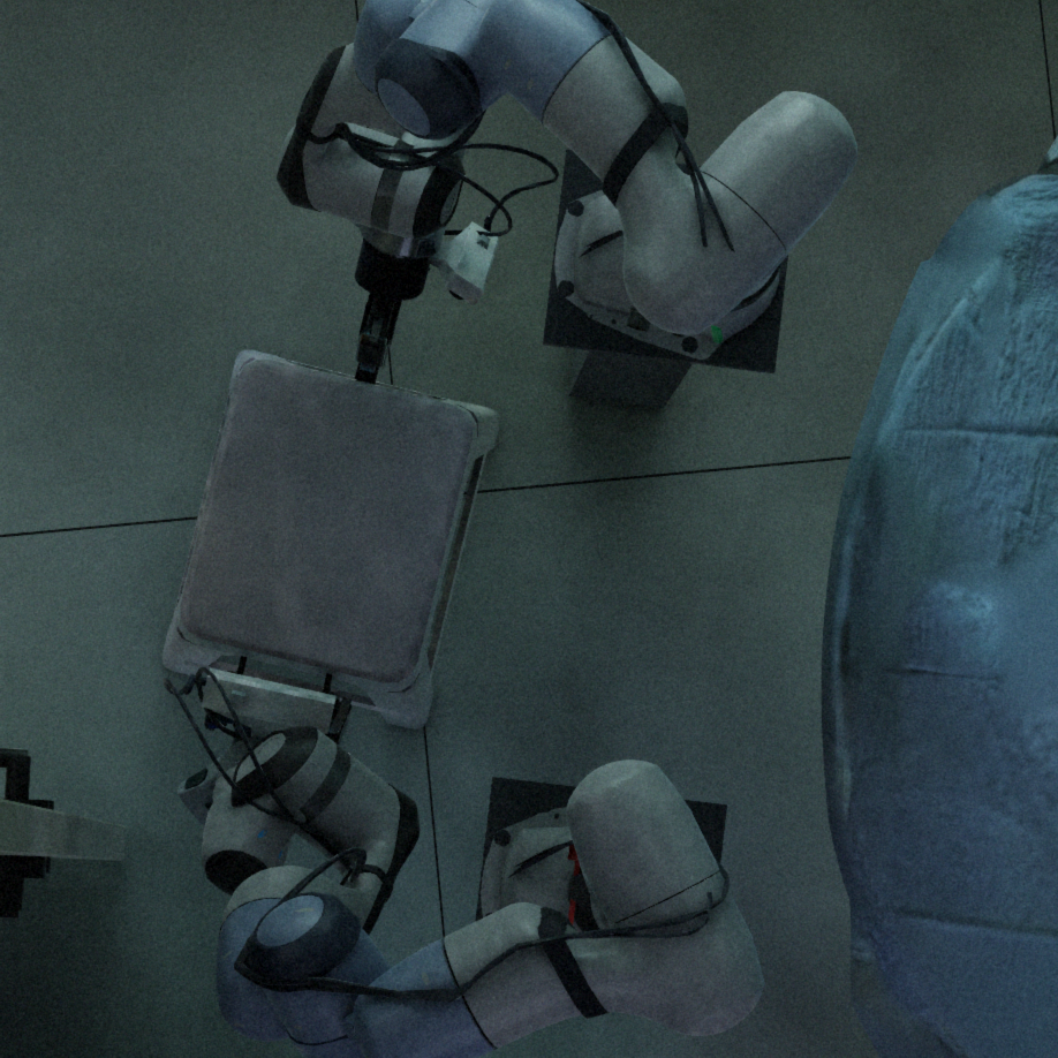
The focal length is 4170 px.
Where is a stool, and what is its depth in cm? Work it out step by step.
Location: (385, 481)
Opposite edges: (298, 670), (369, 382)
Span in the image = sqrt((369 - 298)^2 + (670 - 382)^2) = 297 px
Actual span: about 31.1 cm
Depth = focal length * actual span / span in the image = 4170 * 31.1 / 297 = 436.7 cm
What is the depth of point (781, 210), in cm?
373.2
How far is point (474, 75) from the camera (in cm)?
396.5
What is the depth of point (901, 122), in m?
4.884
